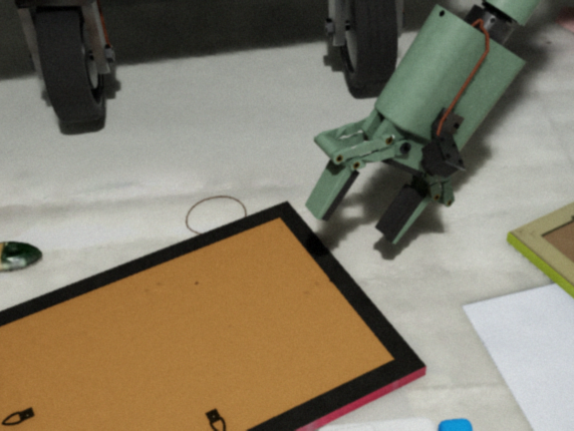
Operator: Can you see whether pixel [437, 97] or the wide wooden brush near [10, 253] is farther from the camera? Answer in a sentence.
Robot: I'd go with the wide wooden brush near [10, 253].
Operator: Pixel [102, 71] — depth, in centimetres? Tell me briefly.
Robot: Depth: 90 centimeters.
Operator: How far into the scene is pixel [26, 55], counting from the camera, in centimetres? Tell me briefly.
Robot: About 110 centimeters.
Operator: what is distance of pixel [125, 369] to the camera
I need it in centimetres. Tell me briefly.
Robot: Roughly 66 centimeters from the viewpoint.
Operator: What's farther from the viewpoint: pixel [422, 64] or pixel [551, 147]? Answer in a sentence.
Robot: I think pixel [551, 147].
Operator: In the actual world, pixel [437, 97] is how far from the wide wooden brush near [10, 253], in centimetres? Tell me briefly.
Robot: ~44 centimeters
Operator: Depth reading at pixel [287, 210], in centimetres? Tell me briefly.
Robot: Roughly 80 centimeters.
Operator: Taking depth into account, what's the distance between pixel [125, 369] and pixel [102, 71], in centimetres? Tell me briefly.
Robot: Estimated: 39 centimeters.
